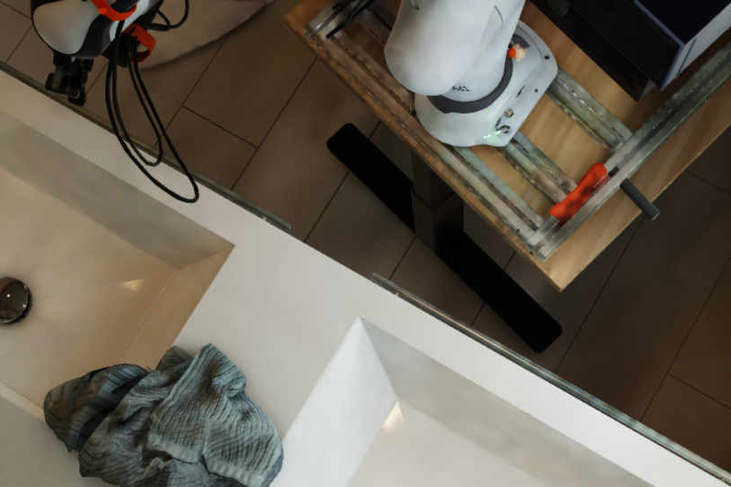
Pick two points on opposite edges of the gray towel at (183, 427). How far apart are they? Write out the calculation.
Actual span ≈ 22.6 cm
Edge pixels: (82, 477), (248, 396)
Span in the image = sqrt((248 - 82)^2 + (477 - 396)^2) = 185 px
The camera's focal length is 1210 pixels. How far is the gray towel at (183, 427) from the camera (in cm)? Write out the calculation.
Depth = focal length * actual span / span in the image = 1210 * 22.6 / 185 = 147.8 cm
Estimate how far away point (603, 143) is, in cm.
179.6
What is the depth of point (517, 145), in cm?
179.5
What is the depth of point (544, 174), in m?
1.772
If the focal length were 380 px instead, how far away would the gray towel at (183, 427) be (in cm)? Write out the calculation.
Depth = focal length * actual span / span in the image = 380 * 22.6 / 185 = 46.4 cm
